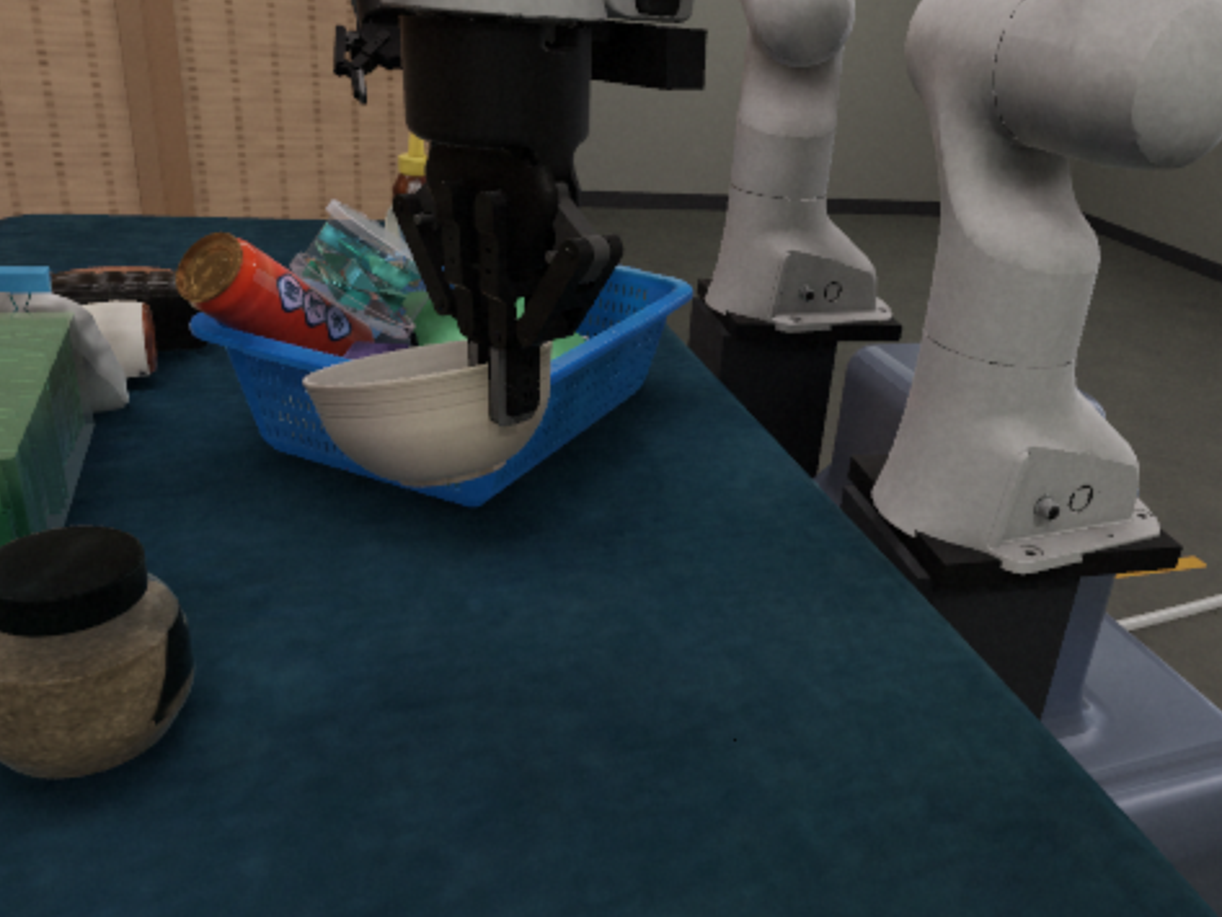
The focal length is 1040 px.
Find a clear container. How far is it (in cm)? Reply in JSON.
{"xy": [329, 251], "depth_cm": 75.9}
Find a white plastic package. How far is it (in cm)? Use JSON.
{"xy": [109, 381], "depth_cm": 80.5}
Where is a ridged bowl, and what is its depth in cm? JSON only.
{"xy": [414, 424], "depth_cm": 46.0}
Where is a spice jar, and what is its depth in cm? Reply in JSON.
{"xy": [135, 662], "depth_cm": 47.0}
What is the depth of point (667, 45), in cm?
43.5
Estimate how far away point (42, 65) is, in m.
1.496
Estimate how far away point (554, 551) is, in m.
0.708
